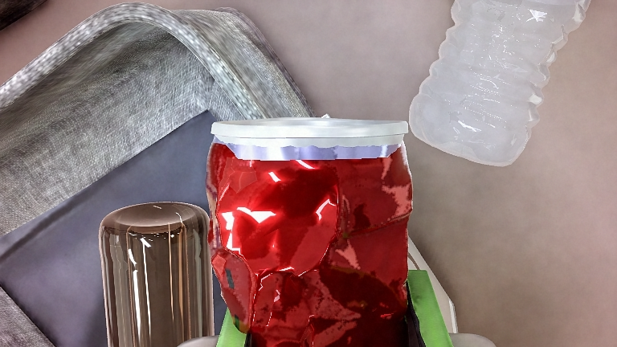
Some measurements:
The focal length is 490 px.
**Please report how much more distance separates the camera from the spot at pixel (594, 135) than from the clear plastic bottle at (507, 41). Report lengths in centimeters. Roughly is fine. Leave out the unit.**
6

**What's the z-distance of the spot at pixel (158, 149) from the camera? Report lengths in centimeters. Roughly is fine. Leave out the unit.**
26

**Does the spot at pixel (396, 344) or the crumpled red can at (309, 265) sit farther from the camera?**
spot at pixel (396, 344)

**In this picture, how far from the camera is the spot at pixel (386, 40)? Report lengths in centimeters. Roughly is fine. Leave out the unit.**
25

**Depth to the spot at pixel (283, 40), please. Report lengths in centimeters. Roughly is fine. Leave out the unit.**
25

